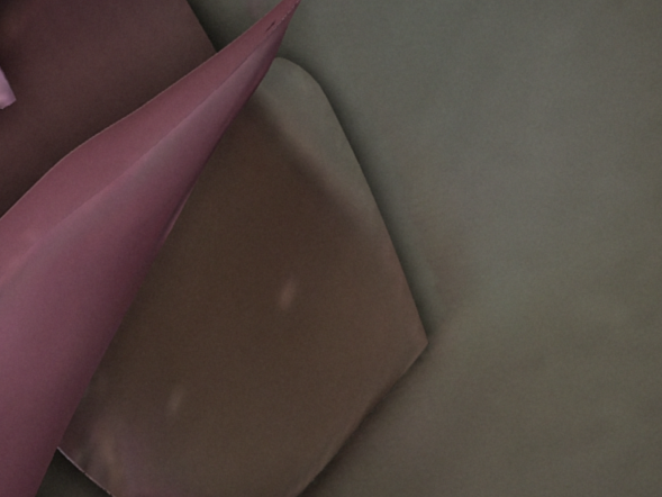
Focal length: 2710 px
Q1. How far back from the lens is the surface at (456, 428)?
A1. 100.2 cm

Q2. How far back from the lens is the surface at (247, 417)?
A2. 98.1 cm

Q3. How far back from the lens is the surface at (172, 124)?
A3. 94.3 cm

Q4. How far back from the lens is the surface at (483, 269)?
A4. 101.4 cm

